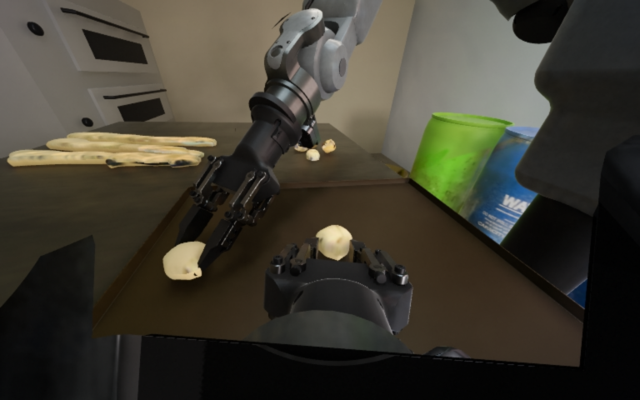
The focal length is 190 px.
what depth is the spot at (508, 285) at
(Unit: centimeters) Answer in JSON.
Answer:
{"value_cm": 22.2}
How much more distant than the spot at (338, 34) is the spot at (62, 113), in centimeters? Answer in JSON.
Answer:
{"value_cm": 78.1}
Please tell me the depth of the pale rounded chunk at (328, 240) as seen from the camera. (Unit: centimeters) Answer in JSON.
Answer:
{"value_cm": 21.0}
